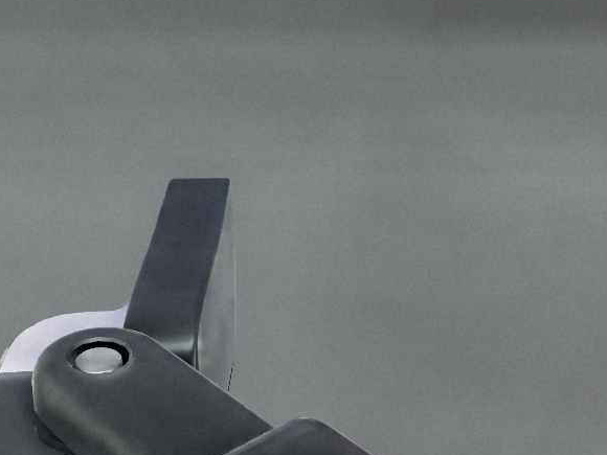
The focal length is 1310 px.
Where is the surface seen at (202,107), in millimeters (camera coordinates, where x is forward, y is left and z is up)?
(228, 17, 21)

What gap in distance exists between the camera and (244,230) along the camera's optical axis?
239mm

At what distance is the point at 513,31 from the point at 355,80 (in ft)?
0.09

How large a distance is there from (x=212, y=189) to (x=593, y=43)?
0.324ft

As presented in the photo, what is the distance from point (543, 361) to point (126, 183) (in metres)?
0.09

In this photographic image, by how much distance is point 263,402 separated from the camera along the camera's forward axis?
0.26m

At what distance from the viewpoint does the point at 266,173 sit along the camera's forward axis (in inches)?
9.20

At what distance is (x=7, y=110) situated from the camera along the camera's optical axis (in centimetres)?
22.9

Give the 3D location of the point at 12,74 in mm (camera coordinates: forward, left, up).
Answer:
(226, 49, 26)

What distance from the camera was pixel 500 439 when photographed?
258 mm

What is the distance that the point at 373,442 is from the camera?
0.26m

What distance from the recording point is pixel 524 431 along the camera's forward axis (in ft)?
0.84

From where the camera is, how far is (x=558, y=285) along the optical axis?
0.24 metres

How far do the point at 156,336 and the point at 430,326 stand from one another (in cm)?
13.1

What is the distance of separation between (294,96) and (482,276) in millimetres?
50

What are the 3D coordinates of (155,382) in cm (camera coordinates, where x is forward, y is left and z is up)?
(11.0, 1.2, -1.3)

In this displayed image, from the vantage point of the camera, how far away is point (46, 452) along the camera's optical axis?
11.2 cm
